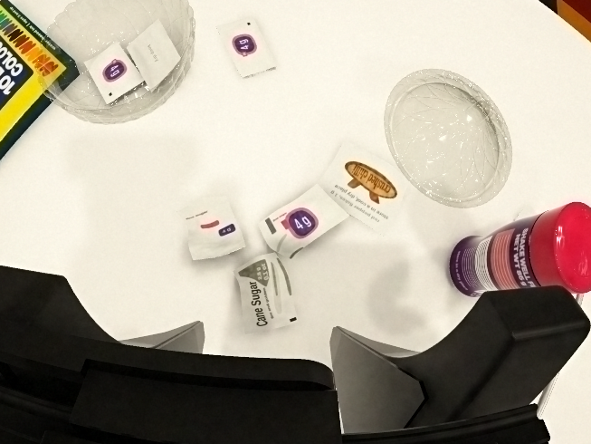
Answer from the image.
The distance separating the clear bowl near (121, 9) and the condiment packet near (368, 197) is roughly 25.5 cm.
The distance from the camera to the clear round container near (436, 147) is 26.2 cm.
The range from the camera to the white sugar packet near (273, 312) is 24.8 cm.
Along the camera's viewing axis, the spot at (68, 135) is 25.8 cm out.
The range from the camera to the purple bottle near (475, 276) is 23.7 cm.
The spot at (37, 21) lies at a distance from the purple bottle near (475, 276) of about 45.6 cm.
